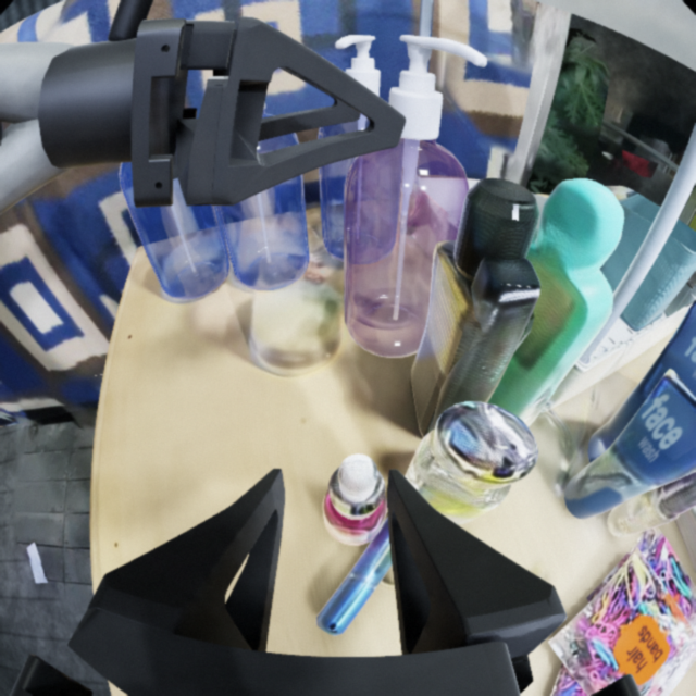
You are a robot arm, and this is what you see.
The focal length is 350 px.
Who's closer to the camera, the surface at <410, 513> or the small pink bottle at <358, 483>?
The surface at <410, 513>
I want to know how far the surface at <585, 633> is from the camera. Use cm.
Approx. 11.3 centimeters
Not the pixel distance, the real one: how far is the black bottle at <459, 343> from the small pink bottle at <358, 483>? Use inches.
Approx. 2.7 inches
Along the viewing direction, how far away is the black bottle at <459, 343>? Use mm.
Approx. 135 millimeters
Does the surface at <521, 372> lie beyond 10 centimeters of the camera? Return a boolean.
True
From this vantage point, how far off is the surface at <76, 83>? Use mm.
Approx. 68 millimeters
